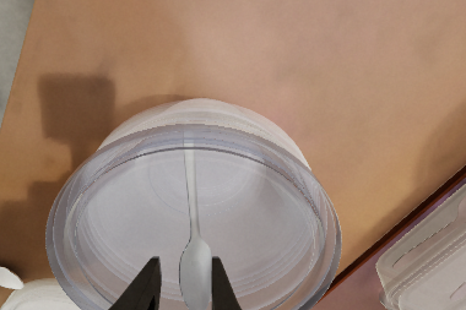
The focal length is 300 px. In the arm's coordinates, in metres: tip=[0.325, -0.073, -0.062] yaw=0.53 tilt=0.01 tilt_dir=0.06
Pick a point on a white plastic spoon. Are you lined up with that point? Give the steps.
White plastic spoon: at (10, 281)
Where the gripper would land: (191, 214)
Error right in the image ≈ -0.171 m
Error up in the image ≈ -0.124 m
Image right, in the arm's axes = (cos(yaw), sin(yaw)) = (cos(0.53), sin(0.53)) = (0.863, 0.506)
Image up, in the arm's axes = (-sin(yaw), cos(yaw)) = (-0.506, 0.863)
Move = error right × image right + error up × image up = -0.171 × (0.863, 0.506) + (-0.124) × (-0.506, 0.863) = (-0.085, -0.194) m
New position = tip + move = (0.325, -0.073) + (-0.085, -0.194) = (0.240, -0.267) m
Distance to move = √((-0.085)² + (-0.194)²) = 0.212 m
Lined up (within 0.02 m)? 0.212 ≥ 0.02, so no
